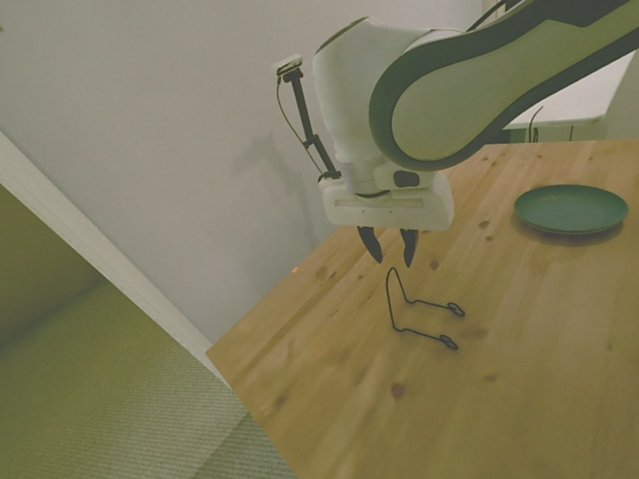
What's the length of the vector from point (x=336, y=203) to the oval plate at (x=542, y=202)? 598 mm.
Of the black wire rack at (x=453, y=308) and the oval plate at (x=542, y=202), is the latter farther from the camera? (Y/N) Y.
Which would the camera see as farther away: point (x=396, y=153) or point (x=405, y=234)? Point (x=405, y=234).
